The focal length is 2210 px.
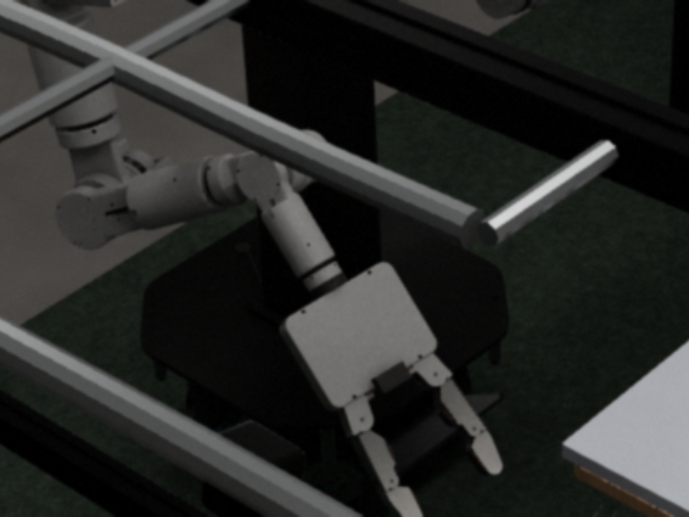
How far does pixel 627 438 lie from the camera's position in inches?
100.08

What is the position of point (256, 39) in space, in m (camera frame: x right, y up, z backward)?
(-0.126, 0.313, -3.152)

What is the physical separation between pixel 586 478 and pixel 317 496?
1.503 metres

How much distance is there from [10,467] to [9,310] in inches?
17.27

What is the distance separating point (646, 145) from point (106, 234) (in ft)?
5.392

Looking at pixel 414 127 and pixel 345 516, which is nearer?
pixel 345 516

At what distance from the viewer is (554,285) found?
3935mm

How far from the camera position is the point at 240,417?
3411 mm

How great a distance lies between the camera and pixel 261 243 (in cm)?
337.9

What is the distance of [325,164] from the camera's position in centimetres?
131.2

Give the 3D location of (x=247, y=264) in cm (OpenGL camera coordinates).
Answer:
(-15.7, -1.0, -356.8)

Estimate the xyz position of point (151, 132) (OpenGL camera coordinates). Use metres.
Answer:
(-0.387, 0.252, -4.419)

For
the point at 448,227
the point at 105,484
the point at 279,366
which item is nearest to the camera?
the point at 448,227

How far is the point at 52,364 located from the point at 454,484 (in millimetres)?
2395

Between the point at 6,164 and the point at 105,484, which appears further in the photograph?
the point at 6,164

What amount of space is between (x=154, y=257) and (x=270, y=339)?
2.314 feet

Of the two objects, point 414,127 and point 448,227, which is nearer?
point 448,227

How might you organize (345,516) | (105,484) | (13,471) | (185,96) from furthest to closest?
(13,471), (105,484), (185,96), (345,516)

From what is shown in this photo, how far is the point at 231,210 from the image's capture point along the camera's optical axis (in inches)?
164.25

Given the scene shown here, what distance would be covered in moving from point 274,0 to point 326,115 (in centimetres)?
169.1

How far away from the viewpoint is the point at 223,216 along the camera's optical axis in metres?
4.158

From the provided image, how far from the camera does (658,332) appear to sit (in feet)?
12.503

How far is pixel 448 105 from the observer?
4.624 ft
